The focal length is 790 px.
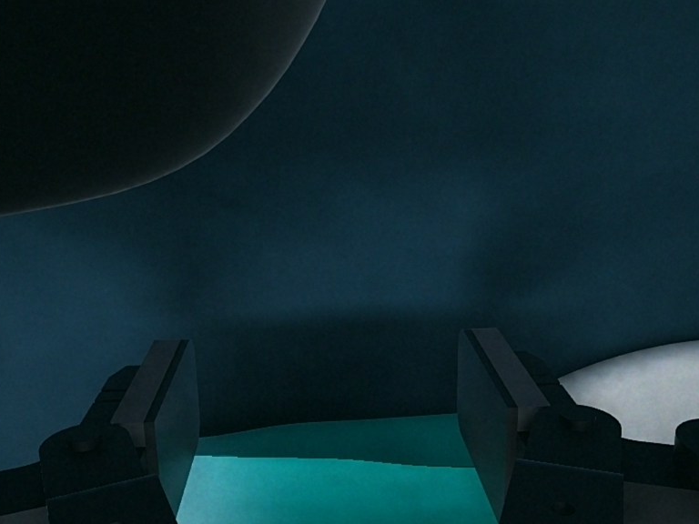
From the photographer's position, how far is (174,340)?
14.7cm

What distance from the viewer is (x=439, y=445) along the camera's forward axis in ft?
0.586

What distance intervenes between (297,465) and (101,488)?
0.214 feet

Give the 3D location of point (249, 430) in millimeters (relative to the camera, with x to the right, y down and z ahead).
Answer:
(-24, 41, 189)

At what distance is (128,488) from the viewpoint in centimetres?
8.8

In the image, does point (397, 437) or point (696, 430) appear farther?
point (397, 437)

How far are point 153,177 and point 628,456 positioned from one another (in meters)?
0.090

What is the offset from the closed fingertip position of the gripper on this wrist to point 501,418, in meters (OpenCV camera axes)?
(0.028, 0.000, -0.030)

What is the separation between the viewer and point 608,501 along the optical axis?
0.084 meters

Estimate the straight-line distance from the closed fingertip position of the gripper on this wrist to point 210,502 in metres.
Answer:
0.032

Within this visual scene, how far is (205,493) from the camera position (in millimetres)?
153

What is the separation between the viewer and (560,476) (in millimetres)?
89

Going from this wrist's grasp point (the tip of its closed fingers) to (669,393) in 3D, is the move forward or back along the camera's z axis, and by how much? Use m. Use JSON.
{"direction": "forward", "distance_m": 0.030}

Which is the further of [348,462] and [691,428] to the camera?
[348,462]

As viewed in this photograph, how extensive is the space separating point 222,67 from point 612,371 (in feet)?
0.534

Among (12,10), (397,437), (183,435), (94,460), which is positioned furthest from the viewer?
(397,437)

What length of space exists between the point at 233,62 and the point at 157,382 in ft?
0.316

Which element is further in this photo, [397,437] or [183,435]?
[397,437]

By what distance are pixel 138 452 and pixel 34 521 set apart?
0.057ft

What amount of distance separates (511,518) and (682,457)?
1.45 inches

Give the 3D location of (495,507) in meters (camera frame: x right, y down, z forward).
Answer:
(0.024, 0.040, 0.128)

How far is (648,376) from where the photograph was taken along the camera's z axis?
0.598 feet

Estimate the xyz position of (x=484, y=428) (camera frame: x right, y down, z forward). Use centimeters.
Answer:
(2.3, 2.8, 13.4)

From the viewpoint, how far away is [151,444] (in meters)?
0.117

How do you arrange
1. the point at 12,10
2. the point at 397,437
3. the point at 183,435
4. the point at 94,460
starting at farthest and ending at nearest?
the point at 397,437 > the point at 183,435 > the point at 94,460 > the point at 12,10

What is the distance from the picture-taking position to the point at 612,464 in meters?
0.100

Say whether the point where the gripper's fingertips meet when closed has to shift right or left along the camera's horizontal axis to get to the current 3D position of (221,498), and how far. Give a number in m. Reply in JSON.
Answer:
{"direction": "left", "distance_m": 0.021}
